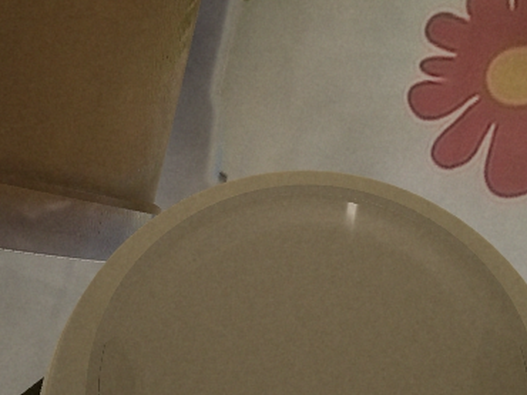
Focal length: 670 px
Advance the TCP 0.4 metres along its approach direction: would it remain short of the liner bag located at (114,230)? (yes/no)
No
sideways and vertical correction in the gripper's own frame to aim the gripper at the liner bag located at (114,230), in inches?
3.4 inches left and 3.7 inches down
